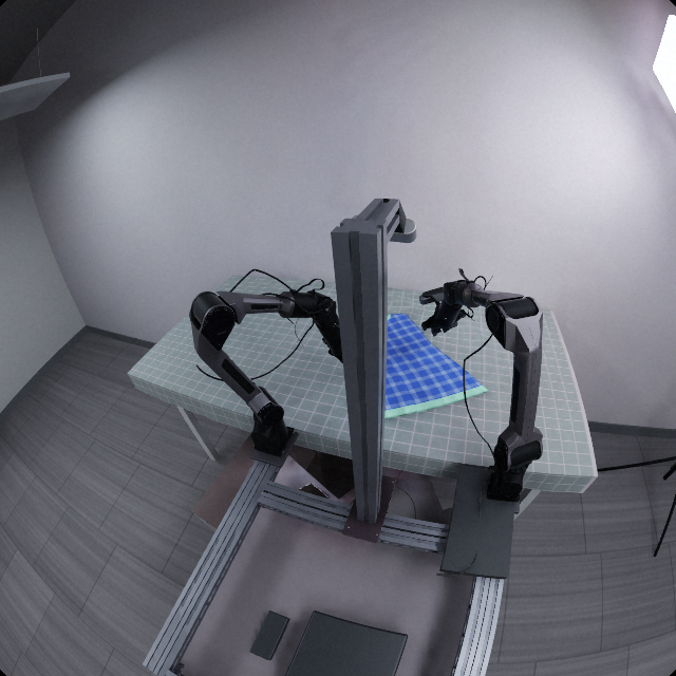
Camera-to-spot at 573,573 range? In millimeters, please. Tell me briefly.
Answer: The camera is 910 millimetres from the spot at 573,573.
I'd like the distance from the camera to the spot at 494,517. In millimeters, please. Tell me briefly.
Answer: Maybe 584 millimetres.
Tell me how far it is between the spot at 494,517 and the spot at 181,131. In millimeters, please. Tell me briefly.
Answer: That's roughly 1880 millimetres.
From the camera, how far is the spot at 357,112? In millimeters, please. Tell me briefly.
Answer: 996 millimetres.
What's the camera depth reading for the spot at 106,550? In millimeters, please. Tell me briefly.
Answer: The camera is 1129 millimetres from the spot at 106,550.
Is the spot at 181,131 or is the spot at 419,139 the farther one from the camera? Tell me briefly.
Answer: It would be the spot at 181,131.
